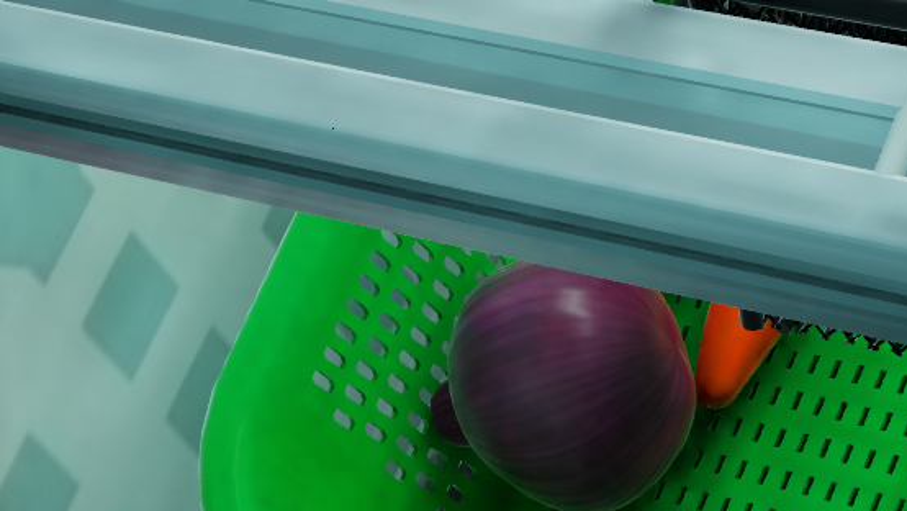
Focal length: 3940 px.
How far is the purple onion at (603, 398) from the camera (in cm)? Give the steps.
Physical span ~ 6.5 cm
Edges: (448, 349), (690, 426)
Span in pixels = sqrt((690 - 448)**2 + (426 - 349)**2) = 254 px
Distance = focal length * physical span / span in pixels = 3940 * 6.5 / 254 = 100.8 cm
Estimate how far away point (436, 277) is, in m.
1.016
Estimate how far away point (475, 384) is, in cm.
98.4
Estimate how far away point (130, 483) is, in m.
1.029
